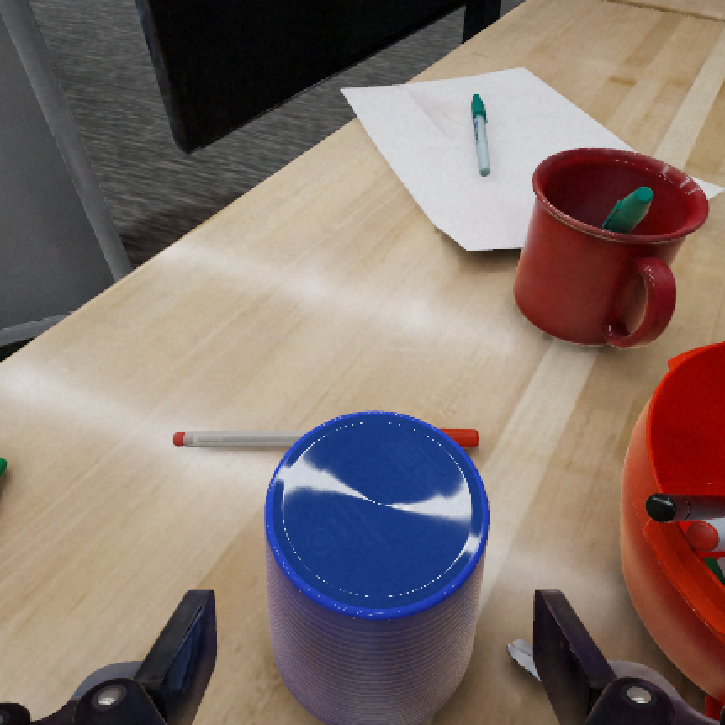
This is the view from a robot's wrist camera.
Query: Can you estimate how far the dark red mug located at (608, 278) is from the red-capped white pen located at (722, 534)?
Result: Somewhere around 16 centimeters.
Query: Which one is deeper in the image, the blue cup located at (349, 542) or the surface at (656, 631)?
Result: That's the surface at (656, 631).
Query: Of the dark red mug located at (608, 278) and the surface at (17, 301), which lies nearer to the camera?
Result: The closer one is the dark red mug located at (608, 278).
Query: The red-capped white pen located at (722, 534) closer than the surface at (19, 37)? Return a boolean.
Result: True
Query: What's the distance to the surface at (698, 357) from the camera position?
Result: Close to 21 centimeters.
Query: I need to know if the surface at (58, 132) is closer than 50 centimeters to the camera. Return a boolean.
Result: False
